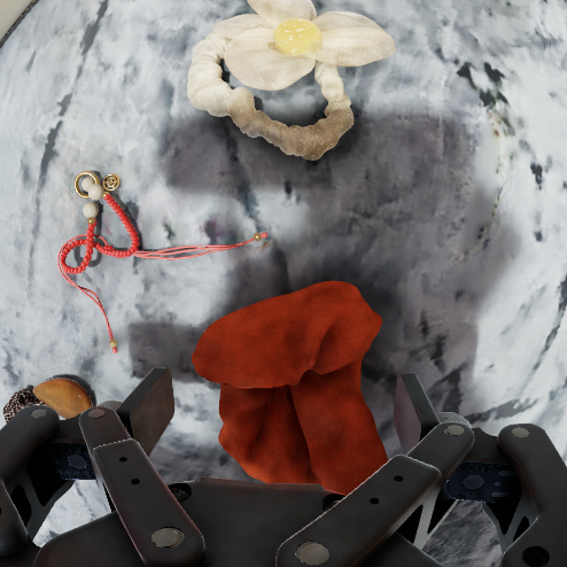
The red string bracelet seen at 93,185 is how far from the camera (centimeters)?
15.7 cm
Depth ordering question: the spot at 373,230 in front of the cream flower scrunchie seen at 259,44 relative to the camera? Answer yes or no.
no
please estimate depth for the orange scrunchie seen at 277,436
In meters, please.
0.152 m
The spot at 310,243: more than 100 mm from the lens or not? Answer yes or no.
yes
